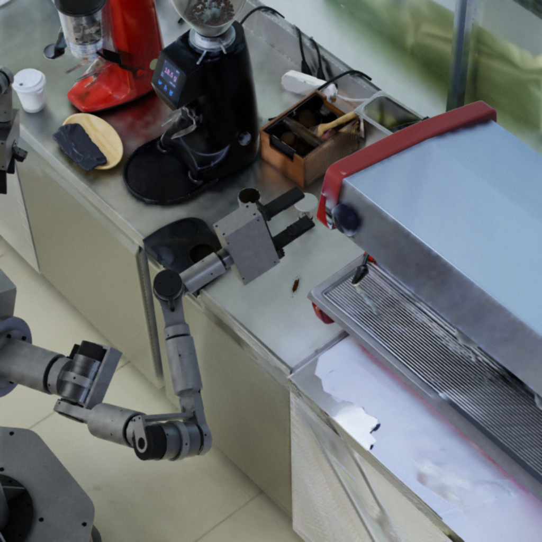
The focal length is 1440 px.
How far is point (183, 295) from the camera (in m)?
2.654
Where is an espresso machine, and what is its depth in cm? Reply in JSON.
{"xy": [455, 217], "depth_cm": 286.8}
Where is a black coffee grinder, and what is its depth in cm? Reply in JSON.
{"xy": [202, 148], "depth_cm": 361.1}
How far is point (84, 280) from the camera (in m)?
4.064
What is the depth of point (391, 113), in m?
3.610
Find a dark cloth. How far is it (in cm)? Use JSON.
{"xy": [86, 152], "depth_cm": 366.6}
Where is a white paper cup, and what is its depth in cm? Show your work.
Location: (37, 104)
Edges: (21, 103), (44, 98)
Span in pixels = √((44 − 21)² + (103 − 98)²) = 24 px
Actual span ≈ 6.1 cm
Depth = focal length × actual span ÷ span in pixels = 1440 × 6.1 ÷ 24 = 366.0 cm
